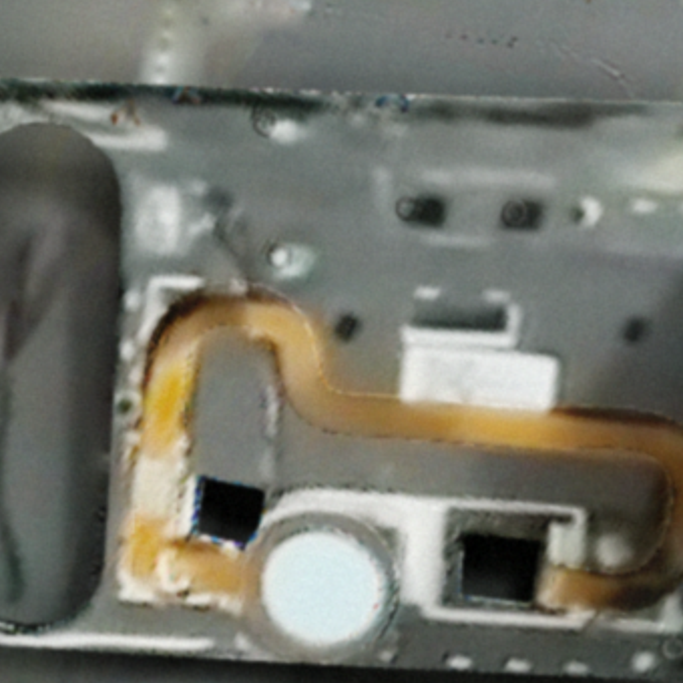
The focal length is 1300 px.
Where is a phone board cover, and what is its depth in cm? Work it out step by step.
Position in the image: (282, 232)
Endpoints: (315, 662), (340, 92)
Apparent size = √((340 - 315)² + (662 - 92)²) = 571 px
Real size ≈ 4.7 cm
Depth = focal length · real size / apparent size = 1300 · 4.7 / 571 = 10.7 cm
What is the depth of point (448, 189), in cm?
10.4
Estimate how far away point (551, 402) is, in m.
0.105
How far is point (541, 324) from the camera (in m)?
0.105
